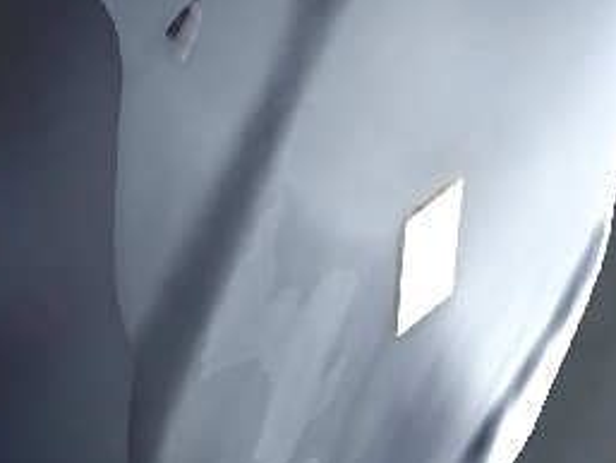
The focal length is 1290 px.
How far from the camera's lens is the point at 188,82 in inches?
7.59

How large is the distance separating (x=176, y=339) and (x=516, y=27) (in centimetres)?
9.3

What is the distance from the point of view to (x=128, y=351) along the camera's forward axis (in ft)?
0.683

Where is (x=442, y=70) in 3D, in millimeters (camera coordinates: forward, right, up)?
(239, 25, 30)

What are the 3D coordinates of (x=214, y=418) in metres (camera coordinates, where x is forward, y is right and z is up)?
(0.231, -0.017, -0.033)

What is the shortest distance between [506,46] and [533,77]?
17 mm

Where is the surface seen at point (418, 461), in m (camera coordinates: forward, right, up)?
(0.299, 0.025, -0.053)

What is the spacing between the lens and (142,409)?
0.215 m

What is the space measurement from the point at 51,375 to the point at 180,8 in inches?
2.31

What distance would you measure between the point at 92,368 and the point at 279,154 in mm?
46

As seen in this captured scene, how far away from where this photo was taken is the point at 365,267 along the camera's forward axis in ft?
0.822

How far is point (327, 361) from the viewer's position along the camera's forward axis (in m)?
0.254

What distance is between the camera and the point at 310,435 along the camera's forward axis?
0.854ft

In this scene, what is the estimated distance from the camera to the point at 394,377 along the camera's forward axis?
27.8 cm

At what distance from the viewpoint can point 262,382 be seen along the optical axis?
23.8cm

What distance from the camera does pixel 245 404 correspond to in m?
0.236
